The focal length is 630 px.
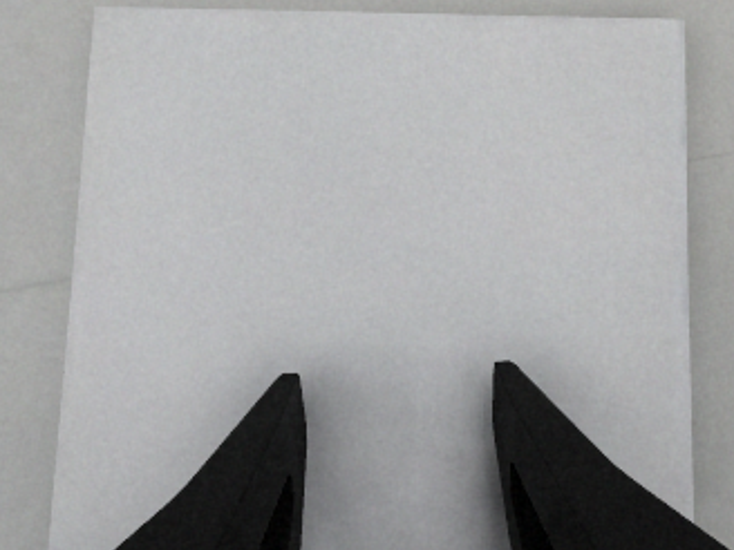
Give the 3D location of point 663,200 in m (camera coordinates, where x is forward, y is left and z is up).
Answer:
(0.107, -0.052, 0.014)

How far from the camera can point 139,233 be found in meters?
0.11

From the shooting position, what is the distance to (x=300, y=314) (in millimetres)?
112

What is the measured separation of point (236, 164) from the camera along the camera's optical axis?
110mm

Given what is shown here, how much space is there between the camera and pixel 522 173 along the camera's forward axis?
10.7 centimetres

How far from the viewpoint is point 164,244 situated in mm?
113

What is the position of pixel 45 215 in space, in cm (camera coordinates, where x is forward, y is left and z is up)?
(11.5, 5.6, 1.2)

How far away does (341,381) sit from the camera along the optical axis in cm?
11.3

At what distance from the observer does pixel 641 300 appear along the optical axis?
109mm

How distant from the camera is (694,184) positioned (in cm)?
11.0

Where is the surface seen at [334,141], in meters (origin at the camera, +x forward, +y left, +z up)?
(0.108, 0.006, 0.025)

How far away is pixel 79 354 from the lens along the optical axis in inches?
4.55
